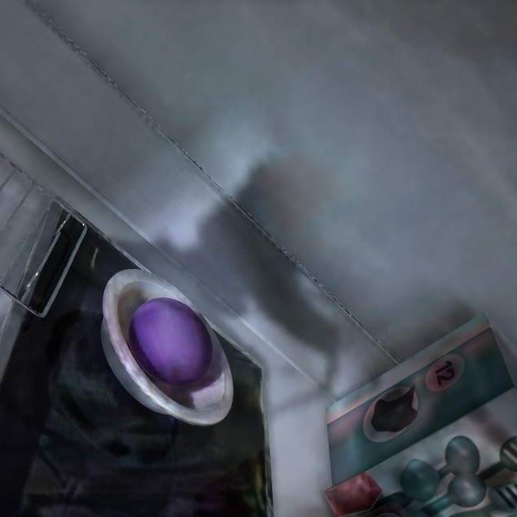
<question>distance camera the purple ball
I need it in cm. Just the number.</question>
<answer>64</answer>
<question>What is the distance between the camera and the dark red block, in cm? Just the number.</question>
<answer>80</answer>
<question>Quick check: width of the purple ball, in cm? Just the number.</question>
<answer>8</answer>
